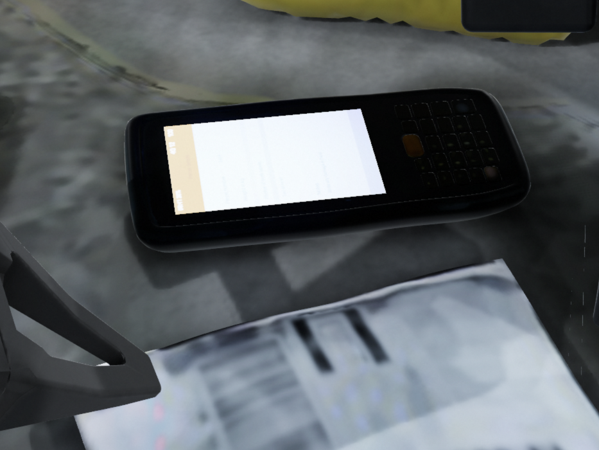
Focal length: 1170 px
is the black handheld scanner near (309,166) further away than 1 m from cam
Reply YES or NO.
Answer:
NO
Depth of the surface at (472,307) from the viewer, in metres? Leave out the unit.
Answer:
0.449
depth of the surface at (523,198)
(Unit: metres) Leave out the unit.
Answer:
0.487
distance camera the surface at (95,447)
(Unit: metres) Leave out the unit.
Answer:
0.401
